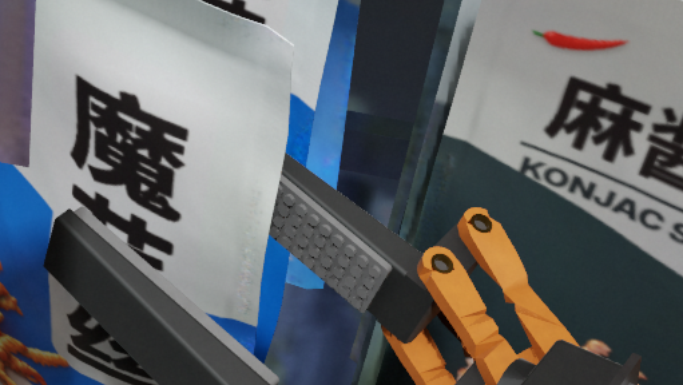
[request] Which has the lower depth value, the surface at <532, 95> or the surface at <111, 118>? Format: JSON
[reply] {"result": "surface at <111, 118>"}
[request] i need the depth for the surface at <198, 123>
Give it in mm. Format: JSON
[reply] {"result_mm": 306}
[request] Please determine whether the surface at <79, 214> is closer to the camera than the surface at <558, 266>. Format: JSON
[reply] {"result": true}
[request] Estimate the distance between the camera and the surface at <631, 86>. Give it in mm. Format: JSON
[reply] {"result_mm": 352}
[request] What's the distance between the surface at <198, 123> and the surface at <558, 266> (mm)? Format: JSON
[reply] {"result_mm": 140}
[request] How much distance separates the camera from the surface at <628, 60> (mm)? Format: JSON
[reply] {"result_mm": 347}
